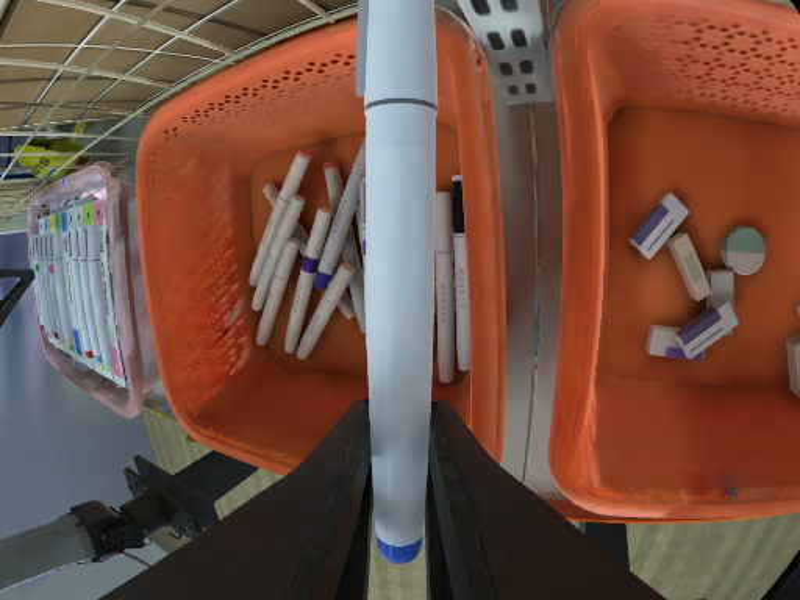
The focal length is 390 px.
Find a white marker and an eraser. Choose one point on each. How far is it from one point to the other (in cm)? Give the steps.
White marker: pixel (391, 272), depth ≈ 6.8 cm
Eraser: pixel (671, 213), depth ≈ 18.5 cm
Offset in the image plane ≈ 16.6 cm
Depth offset = 18.5 - 6.8 = 11.7 cm
Straight-line distance = sqrt(offset in the image plane^2 + depth offset^2) = sqrt(16.6^2 + 11.7^2) = 20.3 cm
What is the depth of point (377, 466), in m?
0.079
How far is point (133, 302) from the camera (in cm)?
30.5
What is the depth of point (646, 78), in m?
0.158
